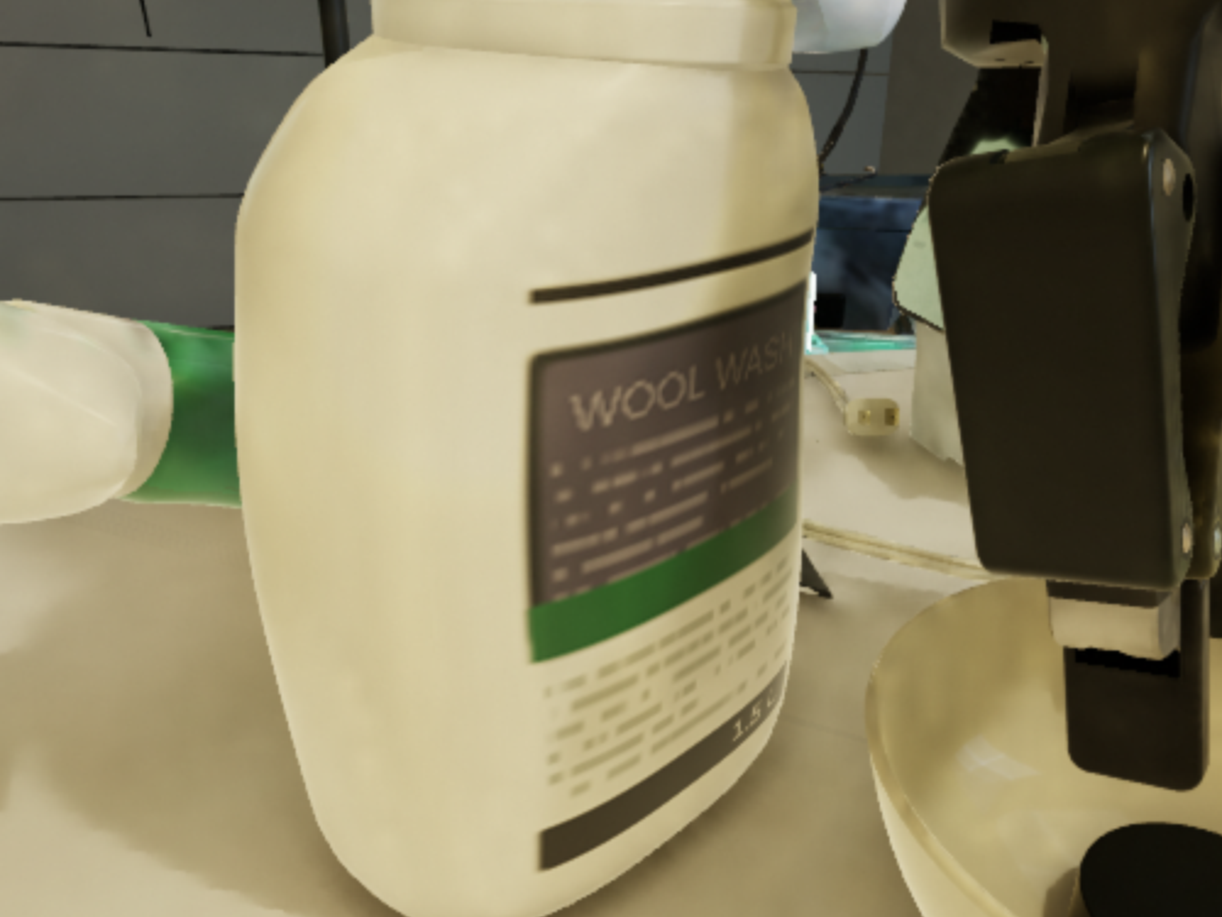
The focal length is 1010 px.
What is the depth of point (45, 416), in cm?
16.8
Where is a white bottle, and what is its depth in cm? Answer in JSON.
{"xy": [446, 671], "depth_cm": 17.3}
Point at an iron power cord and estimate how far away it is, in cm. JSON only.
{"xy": [863, 548], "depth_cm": 33.9}
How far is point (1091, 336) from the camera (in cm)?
12.3
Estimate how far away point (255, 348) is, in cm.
16.5
